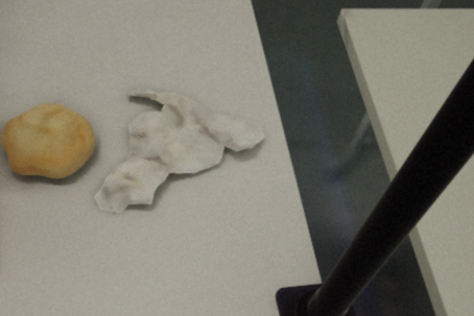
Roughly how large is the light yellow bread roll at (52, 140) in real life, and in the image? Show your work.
True size ≈ 10.5 cm
Edges: (1, 140), (94, 140)
Size in pixels = 94 - 1 = 93 px
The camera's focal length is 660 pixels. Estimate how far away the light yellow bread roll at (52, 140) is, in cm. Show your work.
Depth = focal length × true size / size in pixels = 660 × 10.5 / 93 = 74.5 cm
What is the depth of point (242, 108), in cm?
86.7
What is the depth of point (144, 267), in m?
0.724
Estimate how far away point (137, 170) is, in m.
0.755
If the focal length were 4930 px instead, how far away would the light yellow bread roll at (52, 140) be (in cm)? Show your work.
Depth = focal length × true size / size in pixels = 4930 × 10.5 / 93 = 556.6 cm
